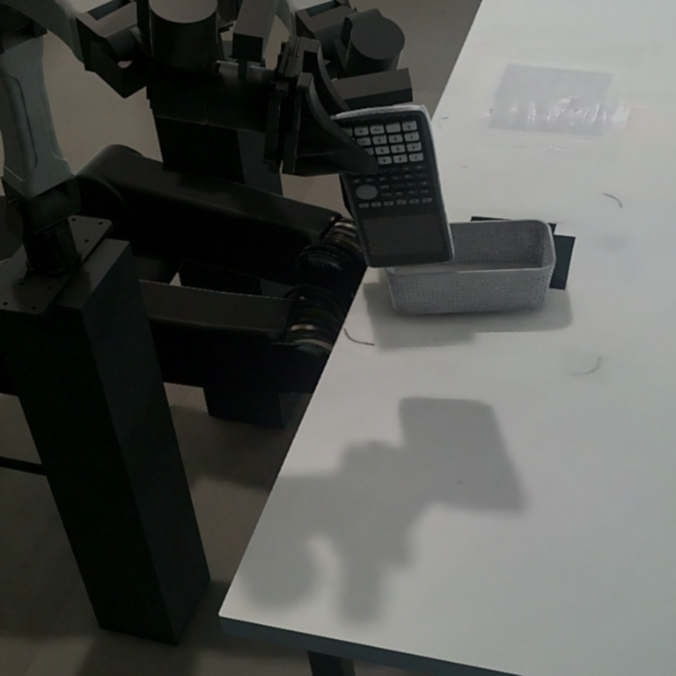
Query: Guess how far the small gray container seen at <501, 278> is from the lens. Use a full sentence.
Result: In camera coordinates, the small gray container seen at <501, 278> has a depth of 129 cm.
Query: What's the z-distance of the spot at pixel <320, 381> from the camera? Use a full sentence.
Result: The spot at pixel <320, 381> appears at a camera distance of 127 cm.
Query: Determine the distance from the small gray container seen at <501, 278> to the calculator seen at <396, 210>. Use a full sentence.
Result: Measured point to point, the small gray container seen at <501, 278> and the calculator seen at <396, 210> are 20 cm apart.
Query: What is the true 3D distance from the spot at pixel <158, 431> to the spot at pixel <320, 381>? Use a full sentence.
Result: The spot at pixel <158, 431> and the spot at pixel <320, 381> sit about 55 cm from each other.
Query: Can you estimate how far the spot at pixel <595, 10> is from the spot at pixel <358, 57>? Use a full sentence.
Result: The 3D distance between the spot at pixel <358, 57> and the spot at pixel <595, 10> comes to 73 cm.
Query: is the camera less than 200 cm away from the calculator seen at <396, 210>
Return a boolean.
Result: True
